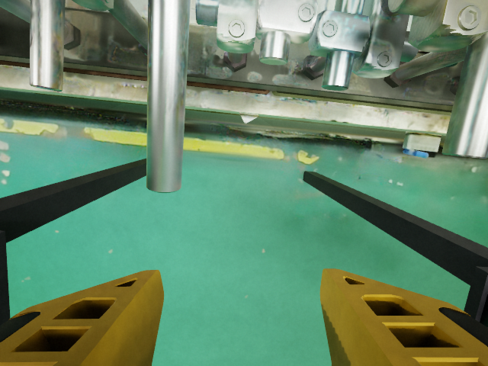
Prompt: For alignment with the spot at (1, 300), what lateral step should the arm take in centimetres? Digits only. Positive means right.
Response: -20

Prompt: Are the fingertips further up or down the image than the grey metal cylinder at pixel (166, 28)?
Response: down

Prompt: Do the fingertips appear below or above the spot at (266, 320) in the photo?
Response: above

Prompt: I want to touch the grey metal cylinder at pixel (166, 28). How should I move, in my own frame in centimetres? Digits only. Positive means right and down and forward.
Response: (-4, -8, +11)

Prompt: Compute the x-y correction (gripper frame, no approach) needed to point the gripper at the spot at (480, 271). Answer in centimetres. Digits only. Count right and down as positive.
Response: (+21, +11)

